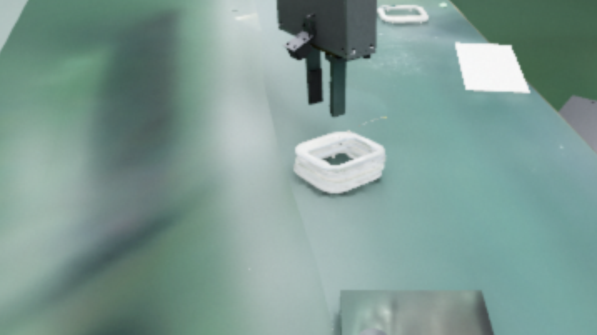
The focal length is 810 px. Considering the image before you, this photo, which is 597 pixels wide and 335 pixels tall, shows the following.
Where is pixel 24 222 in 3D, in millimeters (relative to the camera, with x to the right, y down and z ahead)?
(-303, 61, 926)

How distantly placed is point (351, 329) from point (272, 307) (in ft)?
0.333

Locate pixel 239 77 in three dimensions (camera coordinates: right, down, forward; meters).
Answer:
(-0.093, -0.144, 1.293)

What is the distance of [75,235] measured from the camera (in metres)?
0.902

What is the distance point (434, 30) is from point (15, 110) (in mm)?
750

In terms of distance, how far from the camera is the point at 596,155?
1063mm

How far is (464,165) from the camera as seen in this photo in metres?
1.039

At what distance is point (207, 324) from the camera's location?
0.771 m

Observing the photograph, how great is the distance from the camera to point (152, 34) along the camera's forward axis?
146.6 cm

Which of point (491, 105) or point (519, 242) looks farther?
point (491, 105)

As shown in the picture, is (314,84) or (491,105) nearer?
(314,84)

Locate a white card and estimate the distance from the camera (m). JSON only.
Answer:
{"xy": [492, 70], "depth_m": 1.319}

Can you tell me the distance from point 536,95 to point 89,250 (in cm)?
72.1

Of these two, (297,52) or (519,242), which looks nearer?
(519,242)

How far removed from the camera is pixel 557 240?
887 mm

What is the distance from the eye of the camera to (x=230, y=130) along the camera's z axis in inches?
44.36

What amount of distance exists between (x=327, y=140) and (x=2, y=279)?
16.01 inches

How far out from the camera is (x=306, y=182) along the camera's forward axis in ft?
3.287
